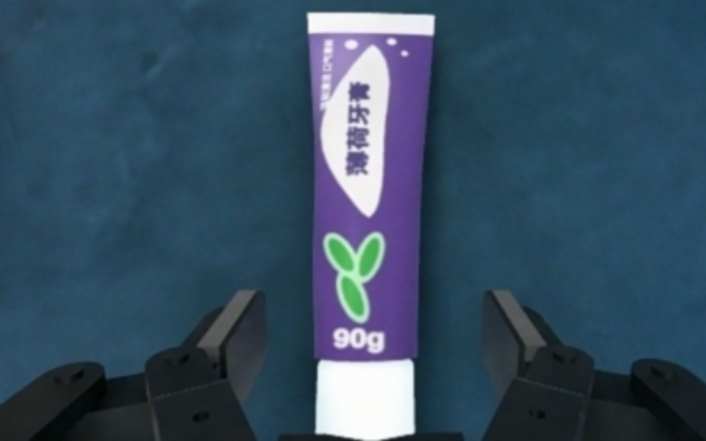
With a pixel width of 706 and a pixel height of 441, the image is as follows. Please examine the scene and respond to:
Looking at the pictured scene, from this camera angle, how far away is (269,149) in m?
0.19

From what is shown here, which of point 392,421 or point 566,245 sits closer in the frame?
point 392,421

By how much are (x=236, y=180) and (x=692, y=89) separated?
0.19 metres

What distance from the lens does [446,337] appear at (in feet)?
0.59

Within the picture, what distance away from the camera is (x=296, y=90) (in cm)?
19.8

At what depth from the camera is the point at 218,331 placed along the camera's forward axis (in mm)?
123

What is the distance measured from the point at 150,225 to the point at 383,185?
89 millimetres

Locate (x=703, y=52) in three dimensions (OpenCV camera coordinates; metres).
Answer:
(0.148, -0.071, 0.194)

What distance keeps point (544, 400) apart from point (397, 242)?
0.08m

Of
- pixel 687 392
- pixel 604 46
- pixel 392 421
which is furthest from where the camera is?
pixel 604 46

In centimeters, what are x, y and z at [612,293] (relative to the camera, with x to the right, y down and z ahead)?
(9.7, 2.7, 17.9)

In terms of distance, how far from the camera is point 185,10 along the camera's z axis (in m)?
0.21

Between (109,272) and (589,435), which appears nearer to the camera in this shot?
(589,435)

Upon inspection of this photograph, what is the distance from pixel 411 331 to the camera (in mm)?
155

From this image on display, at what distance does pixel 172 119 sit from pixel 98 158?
0.03m

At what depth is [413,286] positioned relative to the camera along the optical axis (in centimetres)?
16.0

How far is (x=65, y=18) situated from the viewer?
20.7 centimetres

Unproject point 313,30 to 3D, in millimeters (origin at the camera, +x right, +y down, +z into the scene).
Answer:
(-16, -77, 199)

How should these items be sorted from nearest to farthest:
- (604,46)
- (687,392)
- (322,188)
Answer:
(687,392)
(322,188)
(604,46)

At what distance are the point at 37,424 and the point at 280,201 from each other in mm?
113

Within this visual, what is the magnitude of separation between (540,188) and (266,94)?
0.11 metres

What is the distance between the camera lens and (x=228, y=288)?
18.6 cm

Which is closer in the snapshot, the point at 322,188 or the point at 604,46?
the point at 322,188
